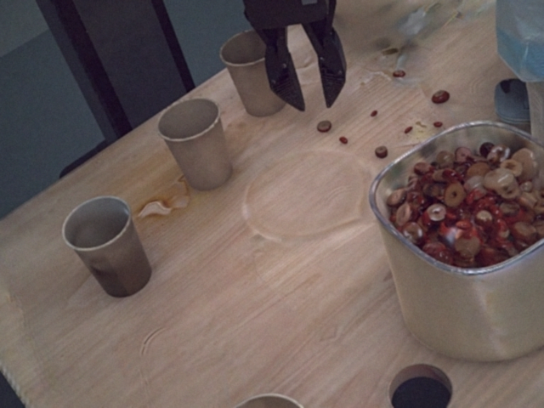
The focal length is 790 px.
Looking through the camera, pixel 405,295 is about 64.2cm away.
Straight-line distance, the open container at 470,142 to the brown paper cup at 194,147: 29.6cm.
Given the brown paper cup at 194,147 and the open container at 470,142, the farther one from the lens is the brown paper cup.
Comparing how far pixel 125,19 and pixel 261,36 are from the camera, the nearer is pixel 261,36.
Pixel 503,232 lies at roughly 57.2cm from the camera.
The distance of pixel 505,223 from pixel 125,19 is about 69.4cm.
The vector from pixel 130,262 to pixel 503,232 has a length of 36.0cm.
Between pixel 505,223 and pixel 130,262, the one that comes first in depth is pixel 505,223.
